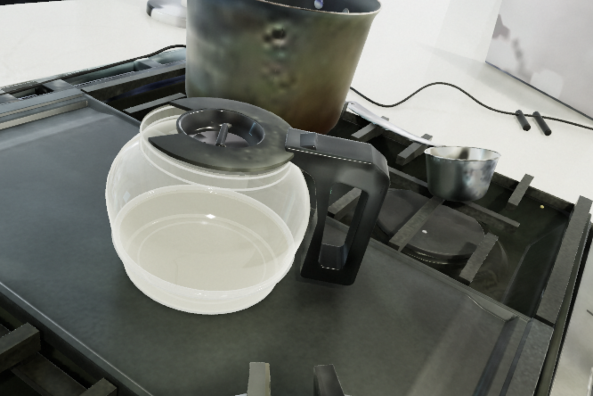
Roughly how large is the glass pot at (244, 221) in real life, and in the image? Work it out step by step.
Physical size ≈ 16.3 cm
Opposite edges: (108, 172), (363, 256)
Apparent size = √((363 - 108)² + (256 - 172)²) = 268 px
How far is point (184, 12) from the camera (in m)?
0.894
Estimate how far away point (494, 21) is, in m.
1.461
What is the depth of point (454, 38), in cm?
119.5
